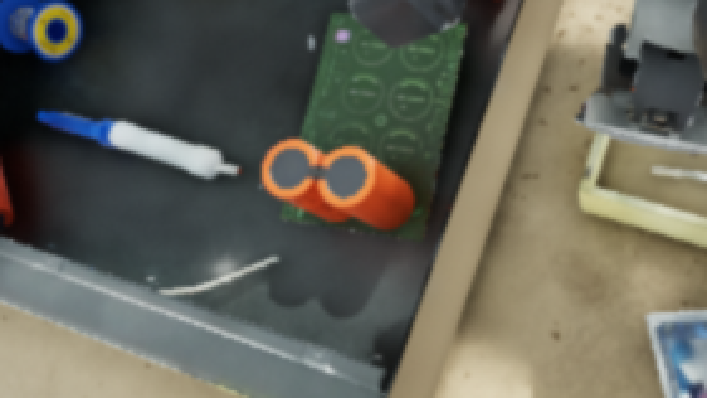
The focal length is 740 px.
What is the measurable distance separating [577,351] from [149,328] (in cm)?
23.7

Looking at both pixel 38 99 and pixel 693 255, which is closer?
pixel 693 255

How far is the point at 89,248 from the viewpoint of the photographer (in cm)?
56.3

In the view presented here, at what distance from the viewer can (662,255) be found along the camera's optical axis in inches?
16.50

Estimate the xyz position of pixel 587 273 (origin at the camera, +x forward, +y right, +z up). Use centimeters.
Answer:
(43.3, 14.2, -4.5)

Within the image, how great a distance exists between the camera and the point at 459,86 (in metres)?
0.50

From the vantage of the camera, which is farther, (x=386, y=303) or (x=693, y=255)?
(x=386, y=303)

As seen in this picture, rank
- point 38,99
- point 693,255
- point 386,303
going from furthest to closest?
1. point 38,99
2. point 386,303
3. point 693,255

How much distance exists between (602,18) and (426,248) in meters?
0.20

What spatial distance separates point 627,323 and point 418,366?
12.7 cm

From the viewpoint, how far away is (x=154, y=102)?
585mm

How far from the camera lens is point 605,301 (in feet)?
1.39

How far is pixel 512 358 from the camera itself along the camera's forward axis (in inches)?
17.10

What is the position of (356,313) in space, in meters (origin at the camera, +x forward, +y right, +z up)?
(0.474, 0.004, -0.072)

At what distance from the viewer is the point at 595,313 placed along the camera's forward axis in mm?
424

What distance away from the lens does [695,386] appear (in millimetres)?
357

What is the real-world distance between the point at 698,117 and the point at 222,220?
0.34 m

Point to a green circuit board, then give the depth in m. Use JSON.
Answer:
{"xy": [386, 132], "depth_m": 0.497}
